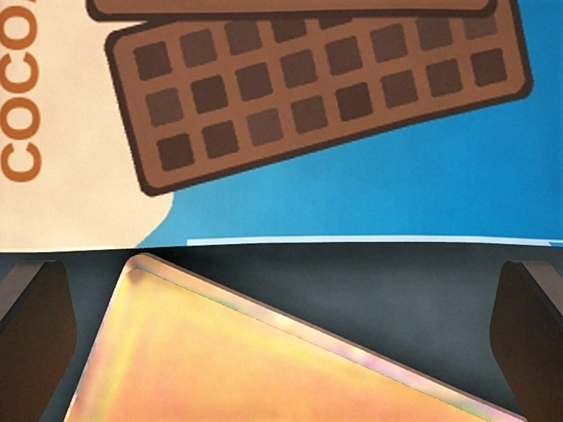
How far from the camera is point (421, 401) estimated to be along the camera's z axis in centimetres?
16.0

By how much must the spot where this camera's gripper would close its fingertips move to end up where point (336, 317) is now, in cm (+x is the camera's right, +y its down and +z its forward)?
(1.6, 1.8, 5.2)

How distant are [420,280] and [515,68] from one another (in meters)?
0.10

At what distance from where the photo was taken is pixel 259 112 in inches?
3.22

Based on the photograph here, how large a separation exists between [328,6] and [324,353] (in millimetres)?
107

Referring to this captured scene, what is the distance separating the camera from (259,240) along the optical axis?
0.08 metres

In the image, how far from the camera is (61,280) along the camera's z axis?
105 mm

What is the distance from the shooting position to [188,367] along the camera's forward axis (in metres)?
0.16

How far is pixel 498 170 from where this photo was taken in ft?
0.27

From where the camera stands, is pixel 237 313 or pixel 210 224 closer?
pixel 210 224

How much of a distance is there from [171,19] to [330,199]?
0.117 feet

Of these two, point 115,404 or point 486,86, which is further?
point 115,404

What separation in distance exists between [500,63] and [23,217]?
0.07m

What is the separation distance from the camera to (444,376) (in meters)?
0.17

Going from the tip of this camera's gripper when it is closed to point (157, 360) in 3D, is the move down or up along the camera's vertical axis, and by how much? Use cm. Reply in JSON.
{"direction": "down", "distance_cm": 2.9}

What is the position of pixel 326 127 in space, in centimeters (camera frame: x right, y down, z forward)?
(0.7, -1.2, 8.2)

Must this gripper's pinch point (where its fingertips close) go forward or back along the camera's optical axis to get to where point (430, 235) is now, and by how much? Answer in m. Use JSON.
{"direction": "back", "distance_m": 0.032}

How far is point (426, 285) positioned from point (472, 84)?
97 millimetres

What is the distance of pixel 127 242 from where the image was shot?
3.26 inches

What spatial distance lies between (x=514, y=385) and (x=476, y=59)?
0.06m

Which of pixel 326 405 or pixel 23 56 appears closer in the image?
pixel 23 56

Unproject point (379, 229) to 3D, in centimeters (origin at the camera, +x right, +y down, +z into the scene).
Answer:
(1.5, 0.3, 8.3)

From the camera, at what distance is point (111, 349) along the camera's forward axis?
16.0 centimetres

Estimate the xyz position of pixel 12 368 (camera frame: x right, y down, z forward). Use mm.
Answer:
(-42, 25, 86)

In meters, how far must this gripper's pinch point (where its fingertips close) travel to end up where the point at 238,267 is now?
0.05
